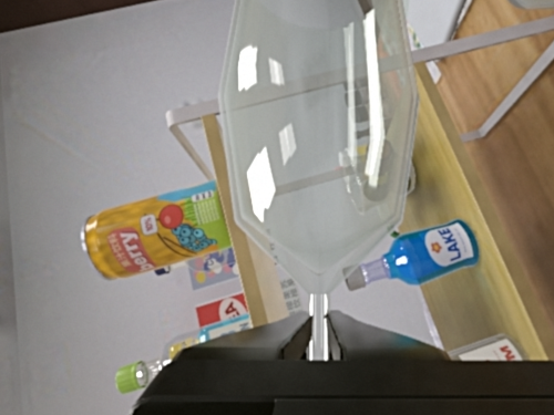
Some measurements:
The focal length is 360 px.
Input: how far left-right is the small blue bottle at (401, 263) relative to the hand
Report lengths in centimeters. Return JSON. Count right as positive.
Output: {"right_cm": 5.7}
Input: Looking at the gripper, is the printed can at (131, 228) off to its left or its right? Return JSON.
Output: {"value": "left"}
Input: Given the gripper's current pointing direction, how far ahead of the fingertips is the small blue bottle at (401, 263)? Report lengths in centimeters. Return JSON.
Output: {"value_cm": 13.1}
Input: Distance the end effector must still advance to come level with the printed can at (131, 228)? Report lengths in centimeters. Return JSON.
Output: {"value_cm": 12.8}
